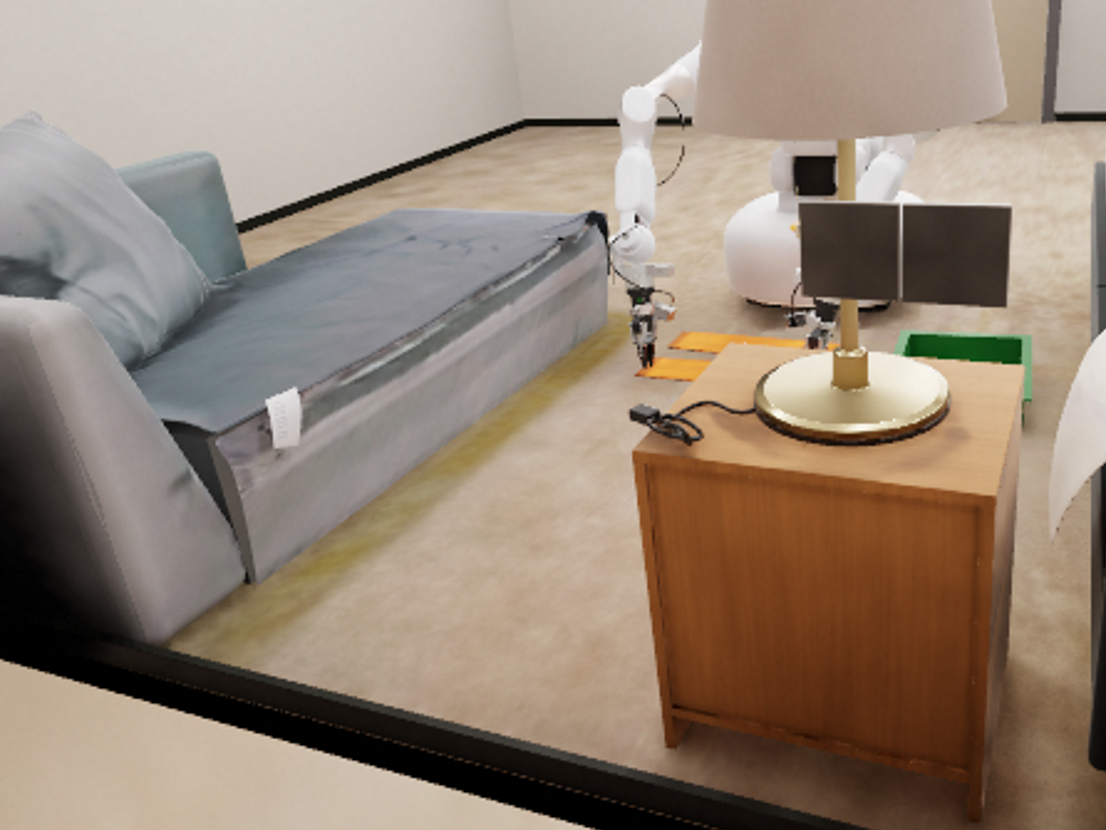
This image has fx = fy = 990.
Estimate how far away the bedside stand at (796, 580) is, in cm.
117.9
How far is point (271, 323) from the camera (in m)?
2.073
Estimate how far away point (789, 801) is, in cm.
122.1
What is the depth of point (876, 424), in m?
1.110
